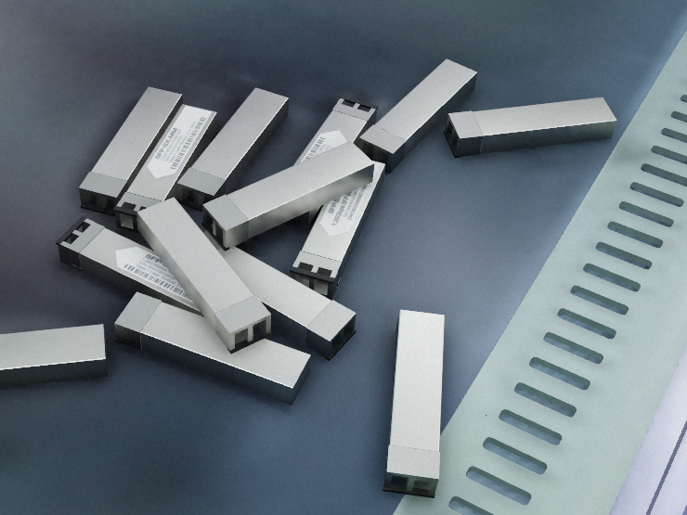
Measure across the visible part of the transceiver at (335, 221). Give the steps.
Real size ≈ 1.5 cm
Endpoints: (318, 214), (361, 233)
Size in pixels = √((361 − 318)² + (233 − 214)²) = 47 px
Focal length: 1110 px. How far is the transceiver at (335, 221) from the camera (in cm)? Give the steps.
Distance from the camera = focal length × real size ÷ size in pixels = 1110 × 1.5 ÷ 47 = 35.4 cm
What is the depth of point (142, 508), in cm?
29.3
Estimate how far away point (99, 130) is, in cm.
39.5
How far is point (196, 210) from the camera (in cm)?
36.8
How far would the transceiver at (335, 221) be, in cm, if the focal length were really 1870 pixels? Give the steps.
Distance from the camera = focal length × real size ÷ size in pixels = 1870 × 1.5 ÷ 47 = 59.7 cm
